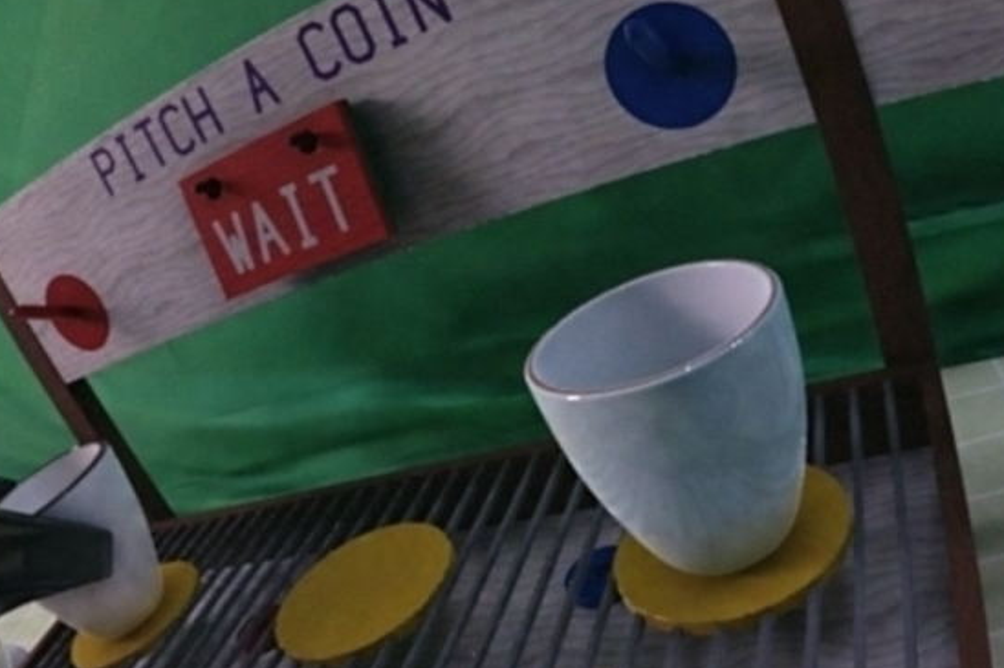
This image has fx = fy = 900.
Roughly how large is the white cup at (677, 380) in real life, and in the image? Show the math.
True size ≈ 9.1 cm
Edges: (629, 282), (765, 555)
Size in pixels = √((765 − 629)² + (555 − 282)²) = 305 px
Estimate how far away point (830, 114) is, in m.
0.27
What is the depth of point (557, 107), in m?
0.29
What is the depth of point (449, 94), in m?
0.30
